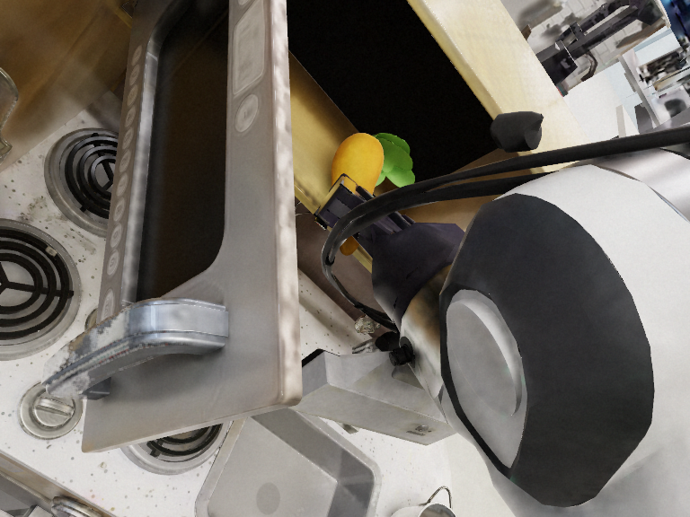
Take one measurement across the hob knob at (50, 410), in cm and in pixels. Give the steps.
Real size: about 3.4 cm
Edge pixels: (32, 405), (71, 417)
Size in the image = sqrt((71 - 32)^2 + (417 - 405)^2) = 41 px
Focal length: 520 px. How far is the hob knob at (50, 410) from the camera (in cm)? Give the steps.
Distance from the camera = focal length * real size / size in the image = 520 * 3.4 / 41 = 43.1 cm
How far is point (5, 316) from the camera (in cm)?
46.9
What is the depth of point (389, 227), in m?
0.331
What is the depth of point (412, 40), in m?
0.466
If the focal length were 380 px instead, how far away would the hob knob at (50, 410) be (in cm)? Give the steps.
Distance from the camera = focal length * real size / size in the image = 380 * 3.4 / 41 = 31.5 cm
